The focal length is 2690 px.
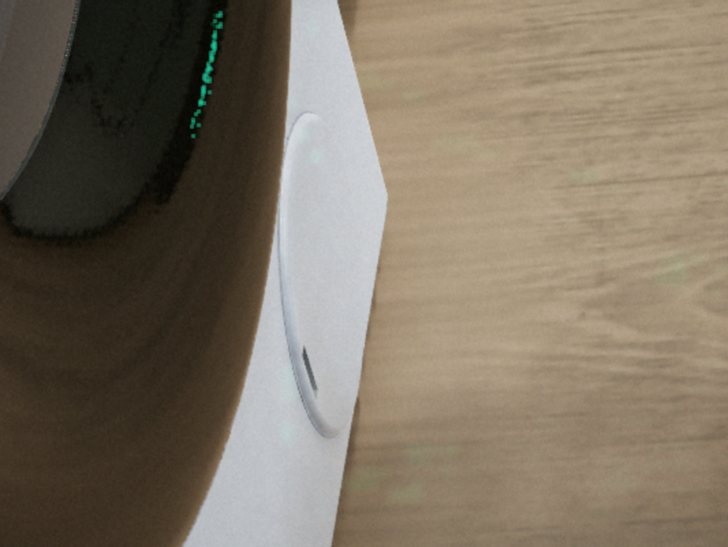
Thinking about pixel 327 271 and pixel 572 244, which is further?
pixel 572 244

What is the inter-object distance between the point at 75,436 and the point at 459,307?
46.5 cm

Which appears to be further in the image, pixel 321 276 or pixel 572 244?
pixel 572 244

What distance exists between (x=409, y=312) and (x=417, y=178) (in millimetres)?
78

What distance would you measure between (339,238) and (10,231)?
35.5cm

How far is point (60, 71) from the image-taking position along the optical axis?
0.638 metres

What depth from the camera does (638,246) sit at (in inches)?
39.83

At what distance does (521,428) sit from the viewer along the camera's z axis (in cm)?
95.3

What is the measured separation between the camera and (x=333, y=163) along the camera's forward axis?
36.83 inches

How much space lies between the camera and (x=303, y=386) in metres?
0.876

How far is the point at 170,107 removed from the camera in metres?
0.663

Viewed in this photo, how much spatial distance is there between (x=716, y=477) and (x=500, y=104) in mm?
233

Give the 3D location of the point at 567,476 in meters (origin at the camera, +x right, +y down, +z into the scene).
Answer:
(0.071, 0.070, 0.931)

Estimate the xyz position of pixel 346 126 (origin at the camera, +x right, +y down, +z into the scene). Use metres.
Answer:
(-0.006, -0.053, 0.971)

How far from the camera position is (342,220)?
0.941 metres

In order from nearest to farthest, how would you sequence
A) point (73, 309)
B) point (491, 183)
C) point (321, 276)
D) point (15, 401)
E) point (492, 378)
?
point (15, 401) < point (73, 309) < point (321, 276) < point (492, 378) < point (491, 183)

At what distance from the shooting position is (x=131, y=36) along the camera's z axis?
2.176 feet
